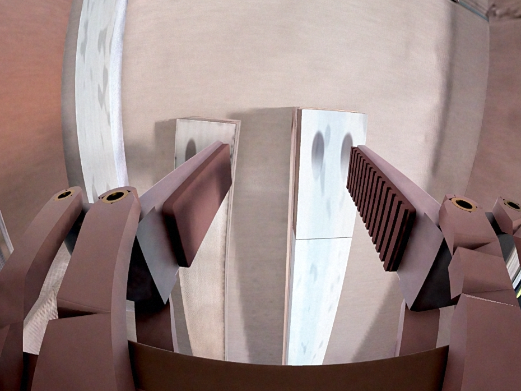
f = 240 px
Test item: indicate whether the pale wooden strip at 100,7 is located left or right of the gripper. Left.
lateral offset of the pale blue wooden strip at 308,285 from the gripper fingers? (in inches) Right 0.6 inches.
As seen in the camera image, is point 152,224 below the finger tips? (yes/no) Yes.
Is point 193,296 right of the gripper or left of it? Left.
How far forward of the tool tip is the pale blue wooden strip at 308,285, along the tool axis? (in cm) 3.4 centimeters.
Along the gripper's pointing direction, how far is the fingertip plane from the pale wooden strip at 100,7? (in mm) 73 millimeters.
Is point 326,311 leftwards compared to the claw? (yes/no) No.
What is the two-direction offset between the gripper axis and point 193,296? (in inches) Left 3.6 inches, then down 5.7 inches.
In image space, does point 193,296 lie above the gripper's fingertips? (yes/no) No.
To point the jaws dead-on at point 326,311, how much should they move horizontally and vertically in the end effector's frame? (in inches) Right 1.4 inches, then down 6.0 inches.
